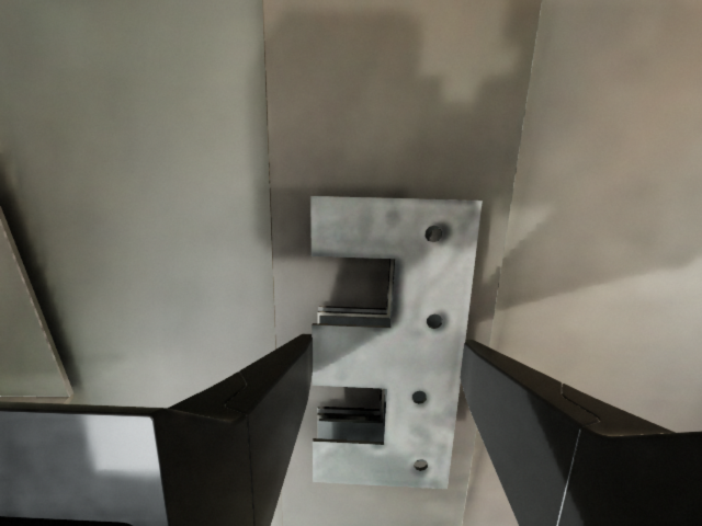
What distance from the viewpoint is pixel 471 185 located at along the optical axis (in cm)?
10.8

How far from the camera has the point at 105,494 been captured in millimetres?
37

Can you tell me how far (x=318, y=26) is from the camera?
96mm

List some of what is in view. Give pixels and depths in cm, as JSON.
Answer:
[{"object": "grey hinge leaf", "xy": [352, 231], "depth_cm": 9.4}]

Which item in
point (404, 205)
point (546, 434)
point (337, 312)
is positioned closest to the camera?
point (546, 434)

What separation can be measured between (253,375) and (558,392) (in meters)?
0.066

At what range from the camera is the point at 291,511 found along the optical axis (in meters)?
0.146

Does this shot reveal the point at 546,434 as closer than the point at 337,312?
Yes

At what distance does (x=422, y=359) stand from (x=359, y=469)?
49 millimetres

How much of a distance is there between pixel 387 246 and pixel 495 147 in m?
0.050

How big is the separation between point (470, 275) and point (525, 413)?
3.9 centimetres

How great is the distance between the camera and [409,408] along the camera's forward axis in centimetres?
10.7

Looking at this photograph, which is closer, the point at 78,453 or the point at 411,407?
the point at 78,453

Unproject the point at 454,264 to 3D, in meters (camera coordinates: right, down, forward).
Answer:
(0.031, 0.000, 0.095)

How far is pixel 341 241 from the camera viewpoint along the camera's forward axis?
0.095 m

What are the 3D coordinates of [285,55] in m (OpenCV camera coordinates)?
(-0.020, -0.064, 0.098)

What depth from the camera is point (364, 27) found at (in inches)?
3.79

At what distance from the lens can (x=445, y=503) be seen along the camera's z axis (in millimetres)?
144
